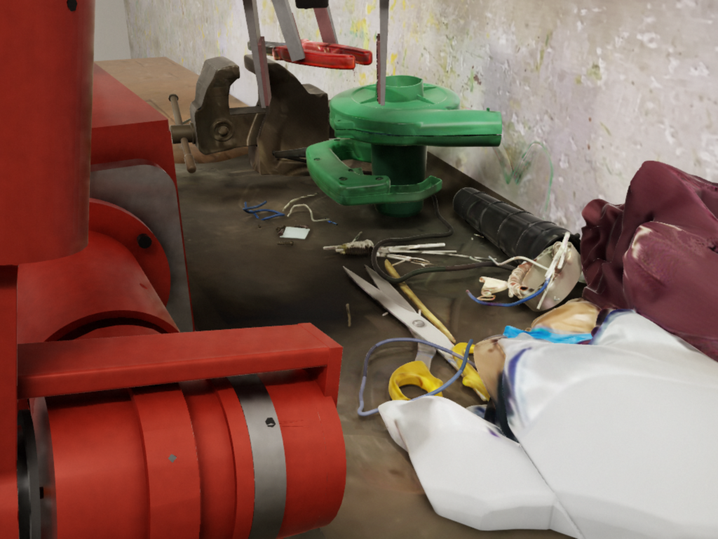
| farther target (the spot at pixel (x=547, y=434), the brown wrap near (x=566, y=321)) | the brown wrap near (x=566, y=321) |
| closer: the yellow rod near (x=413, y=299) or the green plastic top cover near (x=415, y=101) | the yellow rod |
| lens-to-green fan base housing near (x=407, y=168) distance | 85.9 centimetres |
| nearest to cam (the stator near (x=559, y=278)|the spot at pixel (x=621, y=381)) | the spot at pixel (x=621, y=381) |
